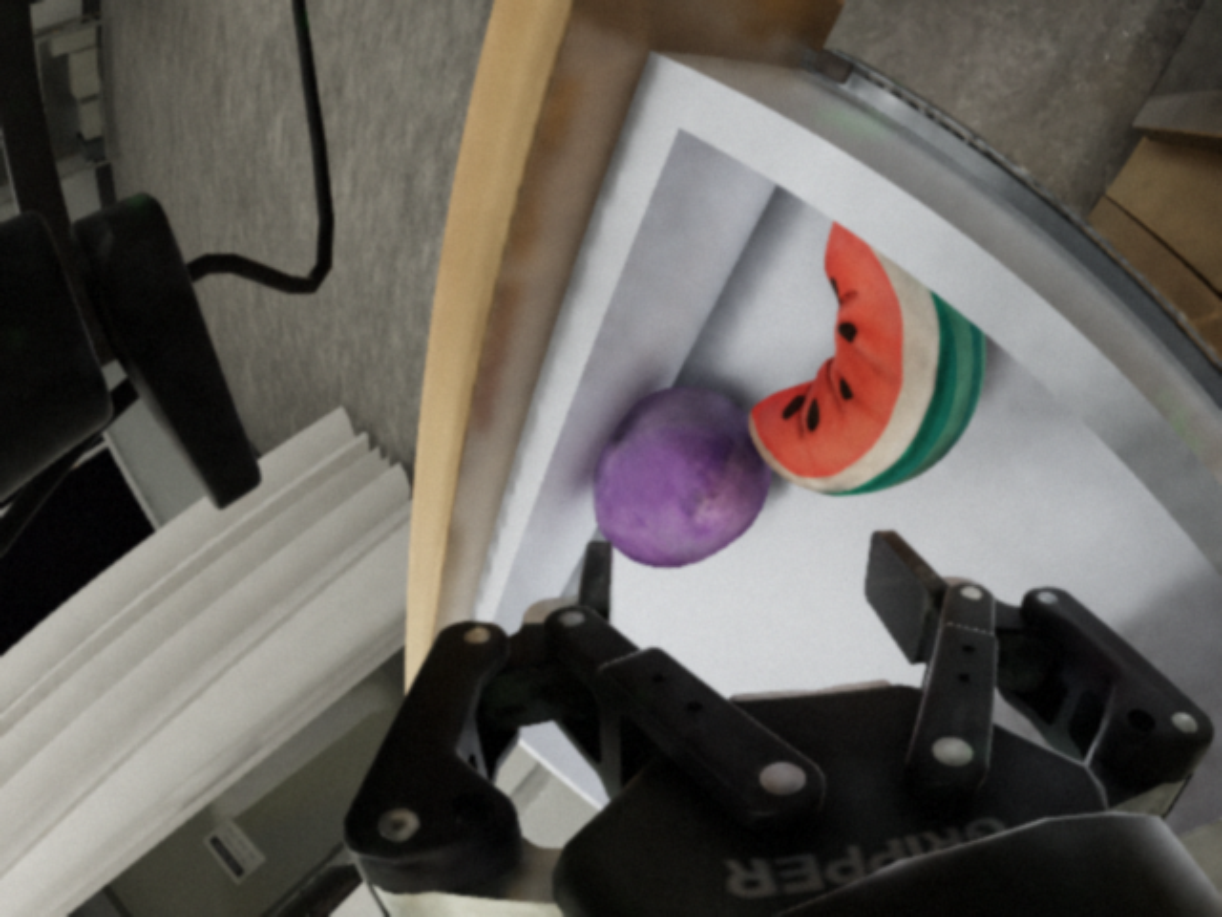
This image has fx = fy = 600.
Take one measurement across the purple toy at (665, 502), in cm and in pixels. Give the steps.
True size ≈ 7.8 cm
Edge pixels: (628, 559), (732, 402)
Apparent size = √((732 − 628)² + (559 − 402)²) = 188 px
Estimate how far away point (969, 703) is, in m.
0.07
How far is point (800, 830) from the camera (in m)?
0.06
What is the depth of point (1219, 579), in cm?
14.7
